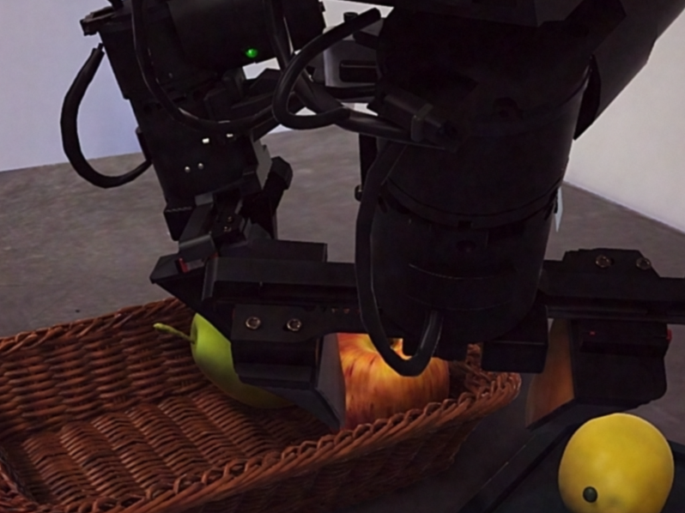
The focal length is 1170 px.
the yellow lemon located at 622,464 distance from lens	57.3cm
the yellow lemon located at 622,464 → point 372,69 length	26.7cm
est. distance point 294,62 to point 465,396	36.1cm
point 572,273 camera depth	40.1cm
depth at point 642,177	106.6cm
